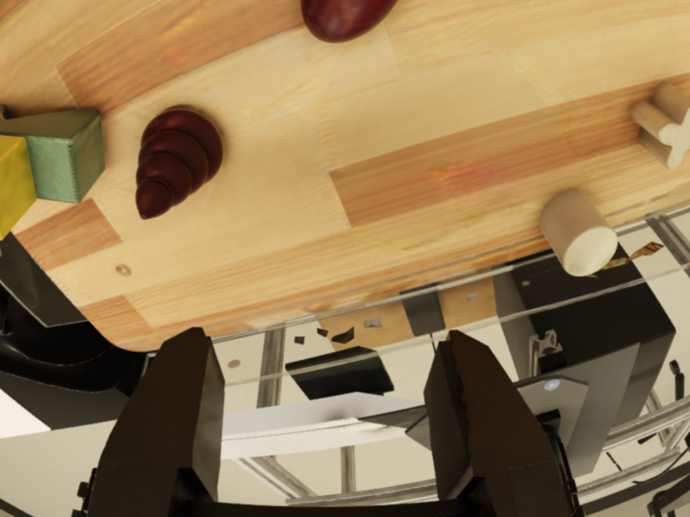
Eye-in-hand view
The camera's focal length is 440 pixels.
the yellow block at (9,202) left/right from fingers	Left: 4in
Euclidean distance to the dark red cone at (169,167) from fingertips	3in
remaining stroke from the gripper tips to the dark red egg at (356,0)	3in
